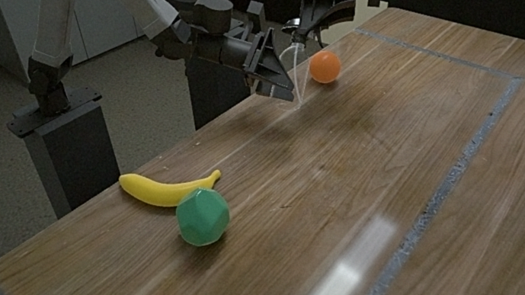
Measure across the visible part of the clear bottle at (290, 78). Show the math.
Physical span ≈ 13.3 cm
Edge pixels: (283, 109), (299, 42)
Span in pixels = √((299 − 283)² + (109 − 42)²) = 69 px
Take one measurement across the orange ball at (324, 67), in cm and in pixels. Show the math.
Physical span ≈ 7.4 cm
Edge pixels: (324, 51), (324, 83)
Span in pixels = 83 − 51 = 32 px
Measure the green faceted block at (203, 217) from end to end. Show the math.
Physical span ≈ 8.0 cm
Edge pixels: (195, 189), (211, 242)
Span in pixels = √((211 − 195)² + (242 − 189)²) = 55 px
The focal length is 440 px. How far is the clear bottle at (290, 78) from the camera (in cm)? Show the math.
Depth = focal length × physical span ÷ span in pixels = 440 × 13.3 ÷ 69 = 84.8 cm
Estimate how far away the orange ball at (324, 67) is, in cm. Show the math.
Depth = focal length × physical span ÷ span in pixels = 440 × 7.4 ÷ 32 = 101.8 cm
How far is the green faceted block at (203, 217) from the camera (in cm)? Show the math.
Depth = focal length × physical span ÷ span in pixels = 440 × 8.0 ÷ 55 = 64.0 cm
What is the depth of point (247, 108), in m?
0.982
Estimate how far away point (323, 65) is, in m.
1.012
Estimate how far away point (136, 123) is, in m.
2.414
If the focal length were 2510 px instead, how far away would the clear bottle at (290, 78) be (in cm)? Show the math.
Depth = focal length × physical span ÷ span in pixels = 2510 × 13.3 ÷ 69 = 483.8 cm
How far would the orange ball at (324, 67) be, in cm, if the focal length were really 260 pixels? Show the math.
Depth = focal length × physical span ÷ span in pixels = 260 × 7.4 ÷ 32 = 60.1 cm
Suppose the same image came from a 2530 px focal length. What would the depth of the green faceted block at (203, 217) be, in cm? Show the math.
Depth = focal length × physical span ÷ span in pixels = 2530 × 8.0 ÷ 55 = 368.0 cm
